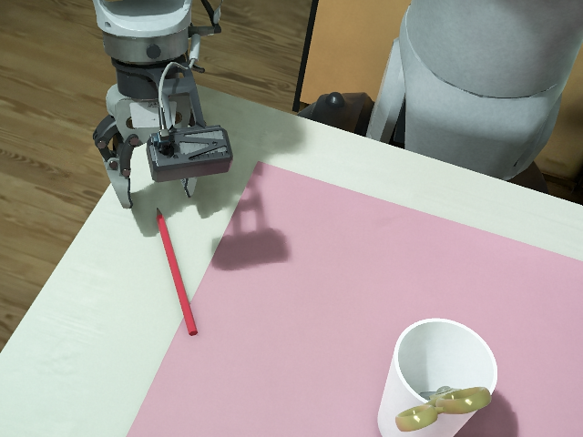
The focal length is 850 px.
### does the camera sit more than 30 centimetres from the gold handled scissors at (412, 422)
yes

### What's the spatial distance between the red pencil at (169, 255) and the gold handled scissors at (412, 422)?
34.4 centimetres

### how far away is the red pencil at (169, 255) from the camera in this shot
83.2 centimetres

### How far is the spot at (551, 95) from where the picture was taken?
107.2 centimetres

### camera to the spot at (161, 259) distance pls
83.8 centimetres

